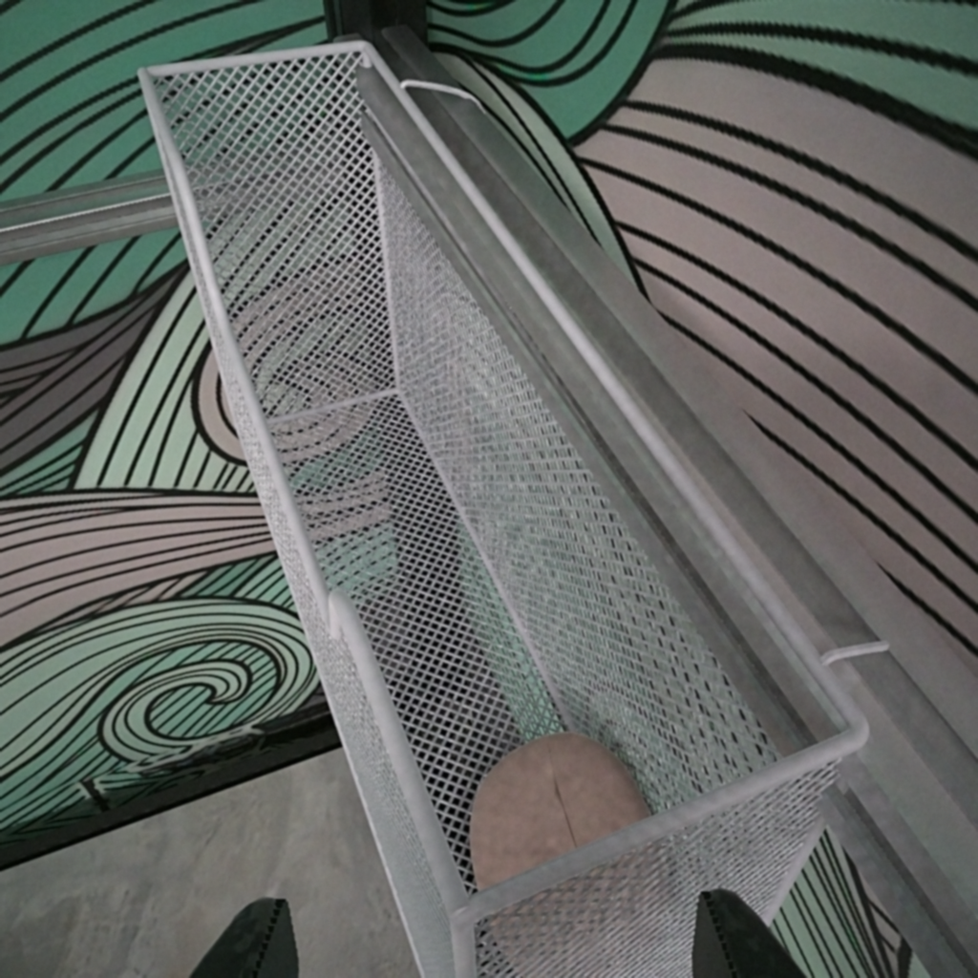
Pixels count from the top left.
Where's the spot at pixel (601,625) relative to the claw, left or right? right
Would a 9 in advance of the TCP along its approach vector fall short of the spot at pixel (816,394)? no
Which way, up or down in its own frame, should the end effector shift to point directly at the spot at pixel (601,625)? down
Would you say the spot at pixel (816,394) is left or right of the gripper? right
